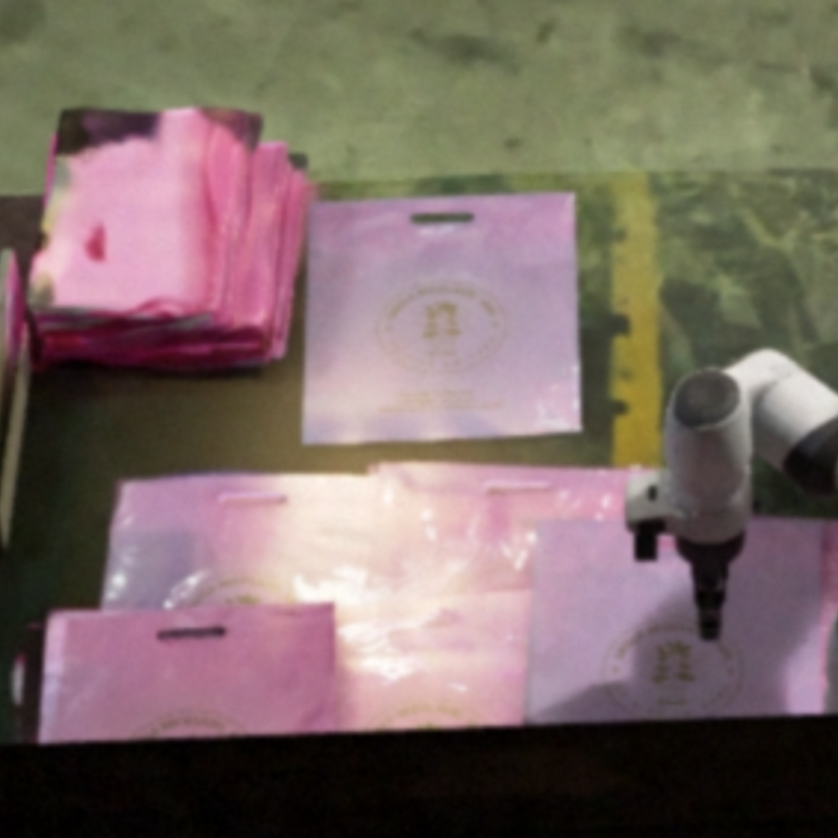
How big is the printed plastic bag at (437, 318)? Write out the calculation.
True size ≈ 32.4 cm
Edge pixels: (305, 323), (577, 313)
Size in pixels = sqrt((577 - 305)^2 + (323 - 313)^2) = 272 px
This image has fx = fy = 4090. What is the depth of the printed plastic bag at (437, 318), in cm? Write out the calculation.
Depth = focal length * true size / size in pixels = 4090 * 32.4 / 272 = 487.2 cm
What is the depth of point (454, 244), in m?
4.957
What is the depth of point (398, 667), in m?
4.529
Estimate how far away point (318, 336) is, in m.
4.866
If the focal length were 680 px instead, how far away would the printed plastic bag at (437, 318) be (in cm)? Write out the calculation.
Depth = focal length * true size / size in pixels = 680 * 32.4 / 272 = 81.0 cm
